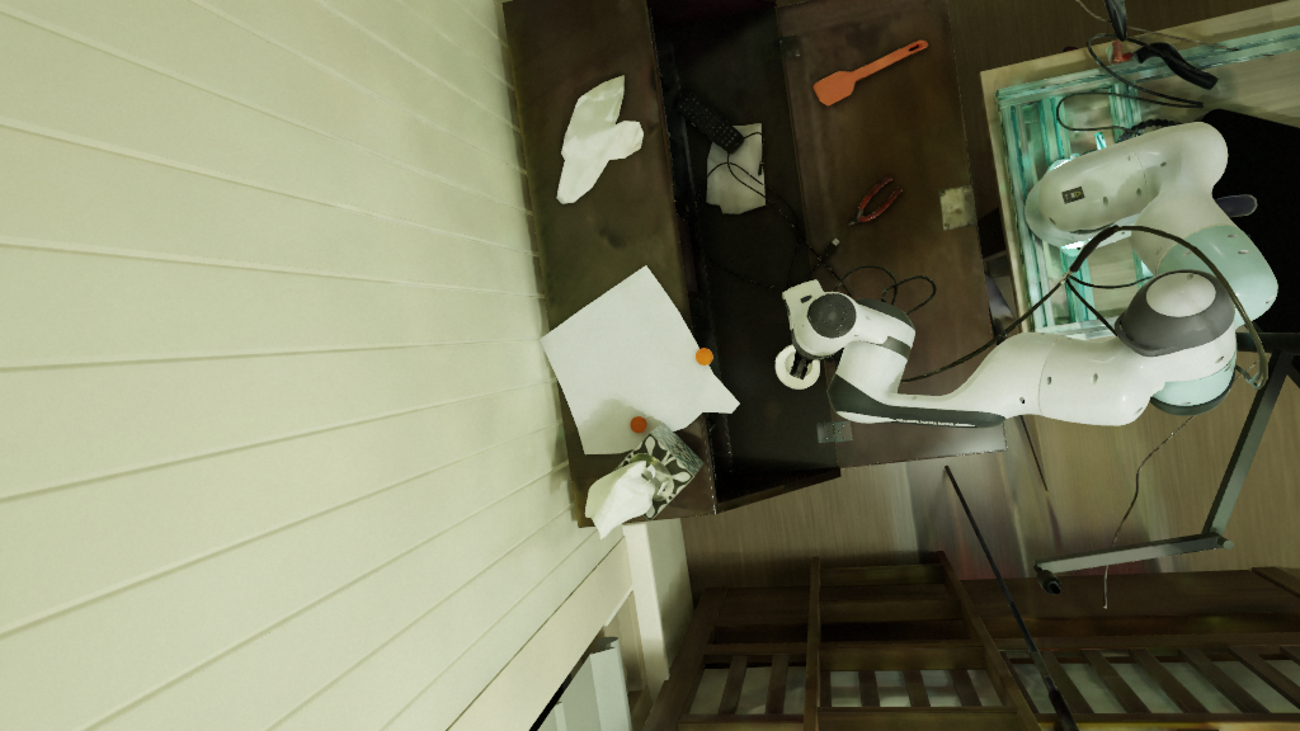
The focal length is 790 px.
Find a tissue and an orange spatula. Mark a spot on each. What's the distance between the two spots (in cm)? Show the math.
Tissue: pixel (613, 509), depth ≈ 131.0 cm
Orange spatula: pixel (834, 93), depth ≈ 162.5 cm
Gap across the image ≈ 90.7 cm
Depth gap = 162.5 − 131.0 = 31.5 cm
Distance = √(gap across the image² + depth gap²) = √(90.7² + 31.5²) = 96.0 cm
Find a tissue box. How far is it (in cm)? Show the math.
Pixel: (660, 448)
Edge pixels: (634, 449), (678, 493)
Size in the image = √((678 − 634)² + (493 − 449)²) = 62 px
Actual size ≈ 10.6 cm
Depth = focal length × actual size / size in the image = 790 × 10.6 / 62 = 135.1 cm
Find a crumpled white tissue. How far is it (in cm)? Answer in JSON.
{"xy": [579, 149], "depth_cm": 147.7}
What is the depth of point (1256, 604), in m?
1.982
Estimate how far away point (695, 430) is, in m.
1.466
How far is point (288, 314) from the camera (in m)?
0.807
